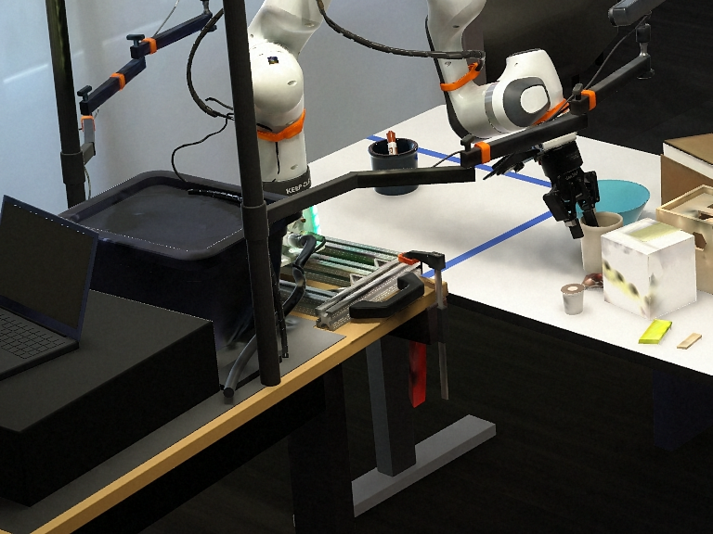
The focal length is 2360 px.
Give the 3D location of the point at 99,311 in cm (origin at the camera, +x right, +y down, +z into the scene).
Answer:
(-43.3, 7.4, 398.5)

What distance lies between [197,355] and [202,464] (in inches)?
16.09

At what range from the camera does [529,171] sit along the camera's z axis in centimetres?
491.9

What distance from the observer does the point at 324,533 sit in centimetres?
465.8

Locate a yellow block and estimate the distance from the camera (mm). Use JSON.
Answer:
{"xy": [662, 327], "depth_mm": 4162}

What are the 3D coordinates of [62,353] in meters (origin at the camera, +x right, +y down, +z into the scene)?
(-0.476, 0.141, 3.828)

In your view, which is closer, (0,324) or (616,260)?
(0,324)

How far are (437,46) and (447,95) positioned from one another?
0.097 meters

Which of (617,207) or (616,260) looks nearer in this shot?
(616,260)

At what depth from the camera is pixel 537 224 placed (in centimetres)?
465.8

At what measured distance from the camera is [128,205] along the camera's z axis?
4.240 meters

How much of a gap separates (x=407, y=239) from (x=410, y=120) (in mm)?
672

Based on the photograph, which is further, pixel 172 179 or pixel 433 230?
pixel 433 230

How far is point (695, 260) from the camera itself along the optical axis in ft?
14.086

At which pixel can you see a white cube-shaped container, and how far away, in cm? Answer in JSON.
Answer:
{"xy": [641, 256], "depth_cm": 417.2}

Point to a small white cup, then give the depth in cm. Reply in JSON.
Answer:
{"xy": [572, 303], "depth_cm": 425.1}

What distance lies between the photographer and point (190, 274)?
3.996 meters

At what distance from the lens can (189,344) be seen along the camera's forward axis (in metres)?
3.875

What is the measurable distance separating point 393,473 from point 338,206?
2.426 feet

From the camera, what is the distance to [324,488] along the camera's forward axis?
15.127 feet
